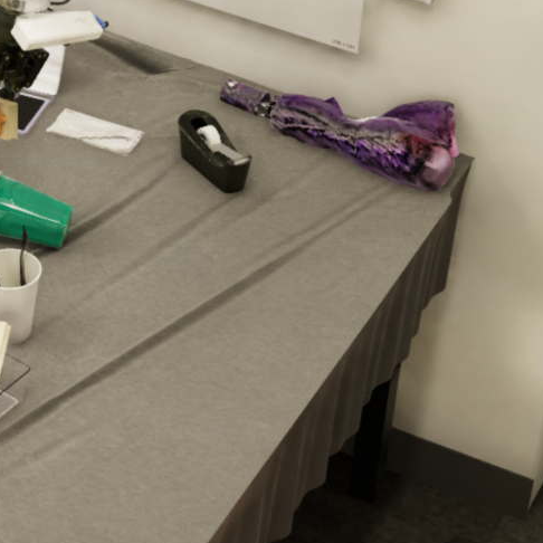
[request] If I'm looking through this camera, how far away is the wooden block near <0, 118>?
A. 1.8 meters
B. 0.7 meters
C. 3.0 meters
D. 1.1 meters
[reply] C
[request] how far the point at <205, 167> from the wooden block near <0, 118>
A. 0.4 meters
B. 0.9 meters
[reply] A
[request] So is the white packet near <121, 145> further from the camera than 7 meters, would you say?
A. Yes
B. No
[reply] B
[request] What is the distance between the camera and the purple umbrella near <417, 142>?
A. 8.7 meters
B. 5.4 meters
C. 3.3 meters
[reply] C
